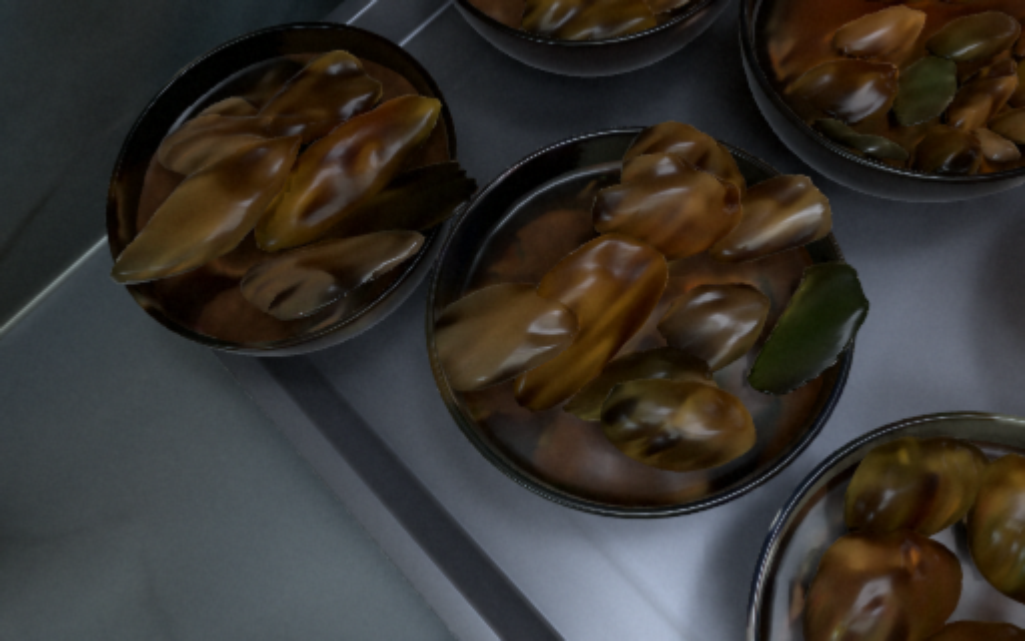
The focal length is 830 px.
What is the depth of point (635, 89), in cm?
29.8
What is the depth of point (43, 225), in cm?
28.9
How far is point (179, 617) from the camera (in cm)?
25.9
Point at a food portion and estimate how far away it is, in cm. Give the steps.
Location: (603, 343)
Edge pixels: (496, 222), (810, 410)
Size in pixels = √((810 - 496)² + (410 - 222)²) = 366 px
Real size ≈ 9.9 cm
Depth = focal length × real size / size in pixels = 830 × 9.9 / 366 = 22.5 cm
